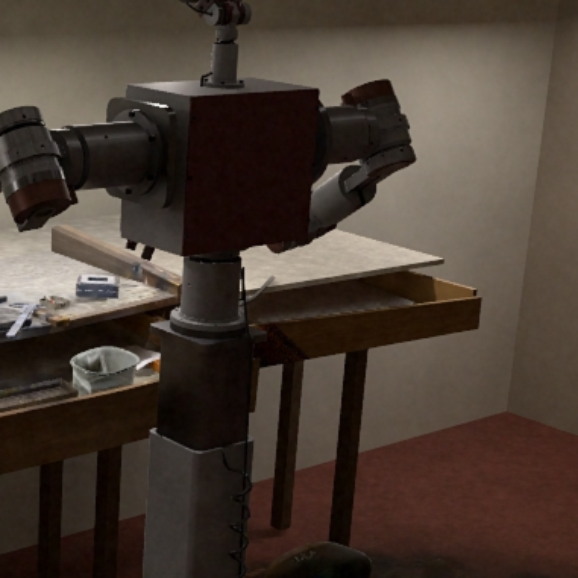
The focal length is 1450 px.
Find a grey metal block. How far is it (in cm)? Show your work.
Position in the image: (97, 290)
Opposite edges: (76, 286), (119, 286)
Span in pixels = 119 - 76 = 43 px
Physical span: about 9.5 cm
Depth = focal length * physical span / span in pixels = 1450 * 9.5 / 43 = 320.3 cm
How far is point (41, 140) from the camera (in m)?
2.18
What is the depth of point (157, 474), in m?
2.61
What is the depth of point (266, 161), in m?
2.40
